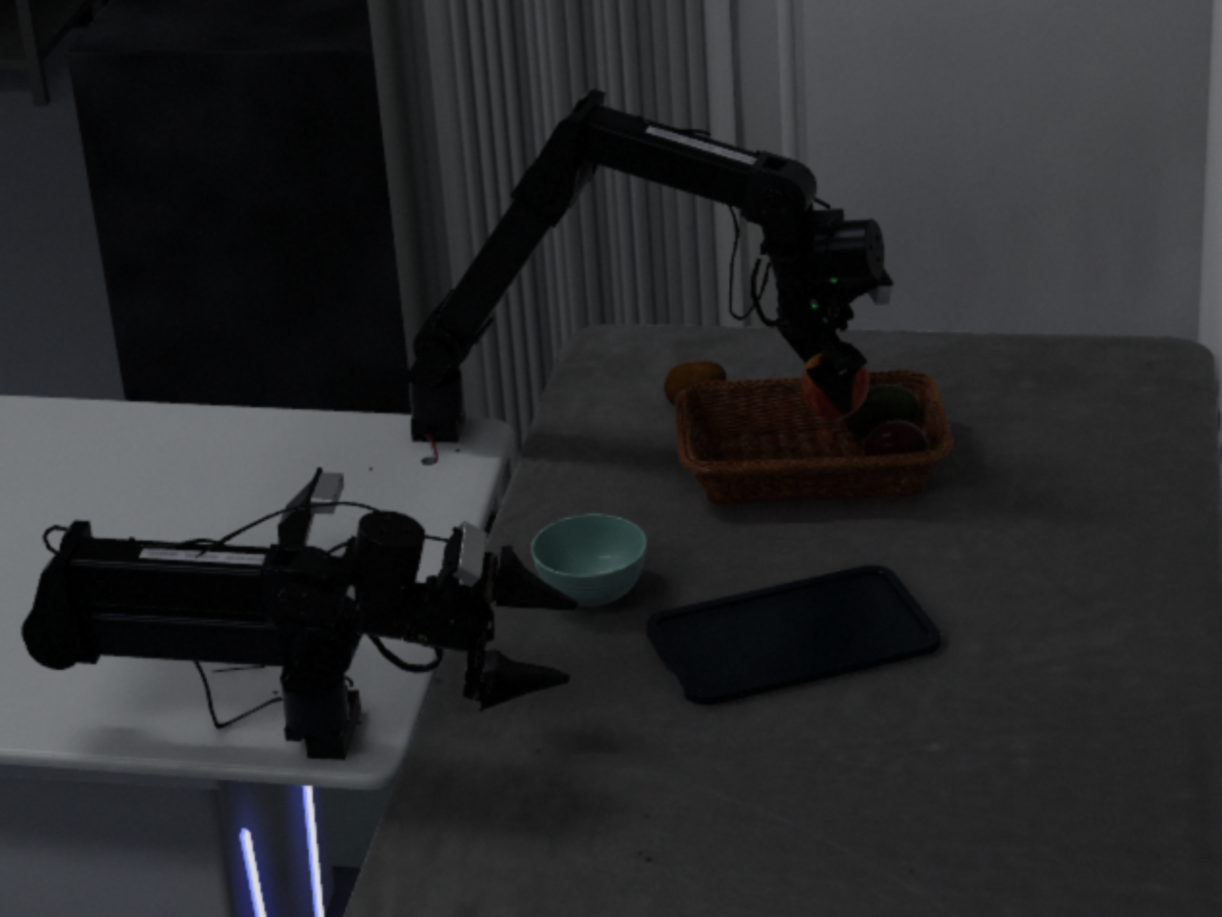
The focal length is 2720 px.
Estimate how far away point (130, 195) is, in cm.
463.4
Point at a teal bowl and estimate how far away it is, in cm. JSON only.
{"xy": [591, 578], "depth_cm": 277.4}
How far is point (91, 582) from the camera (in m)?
2.570
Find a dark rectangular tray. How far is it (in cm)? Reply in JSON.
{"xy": [887, 622], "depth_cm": 275.5}
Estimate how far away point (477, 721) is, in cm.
266.8
